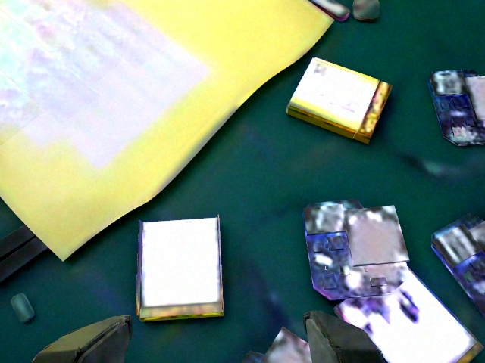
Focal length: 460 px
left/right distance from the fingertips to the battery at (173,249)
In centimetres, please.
left 1.7
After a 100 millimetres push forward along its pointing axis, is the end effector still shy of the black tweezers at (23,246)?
nope
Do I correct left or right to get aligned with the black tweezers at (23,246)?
left
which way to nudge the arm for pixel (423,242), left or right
right
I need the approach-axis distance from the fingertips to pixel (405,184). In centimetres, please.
7.0
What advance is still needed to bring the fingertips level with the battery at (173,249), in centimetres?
5.0
